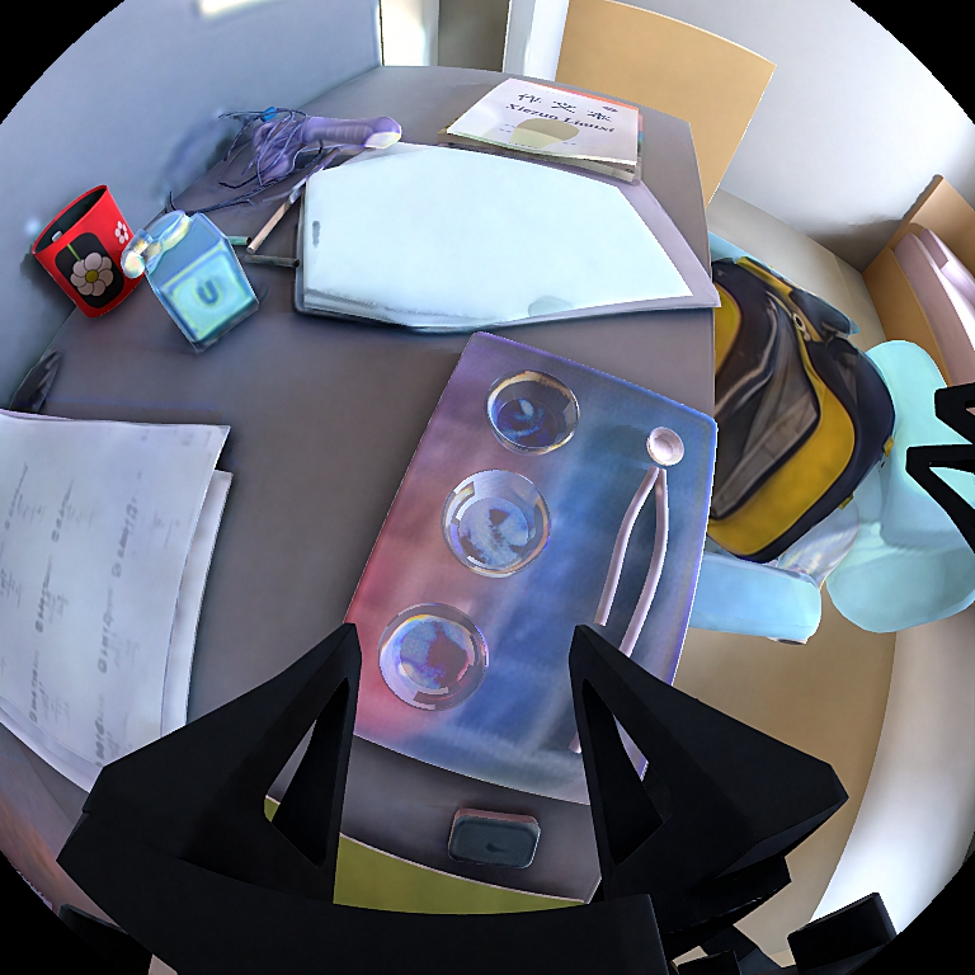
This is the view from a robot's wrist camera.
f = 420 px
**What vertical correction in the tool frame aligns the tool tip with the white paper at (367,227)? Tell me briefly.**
Approximately 15.1 centimeters up.

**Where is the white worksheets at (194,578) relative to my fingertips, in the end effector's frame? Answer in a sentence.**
Go 14.0 centimeters left, 3.1 centimeters down and 6.7 centimeters forward.

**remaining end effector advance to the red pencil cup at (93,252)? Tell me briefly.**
Around 17.7 centimeters to go.

